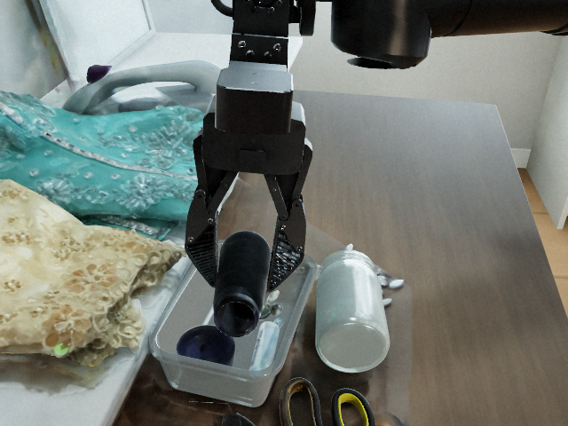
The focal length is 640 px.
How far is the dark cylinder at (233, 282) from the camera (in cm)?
55.0
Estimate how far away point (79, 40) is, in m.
1.011
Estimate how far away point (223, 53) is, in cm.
116.4
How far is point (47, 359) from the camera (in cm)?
51.9
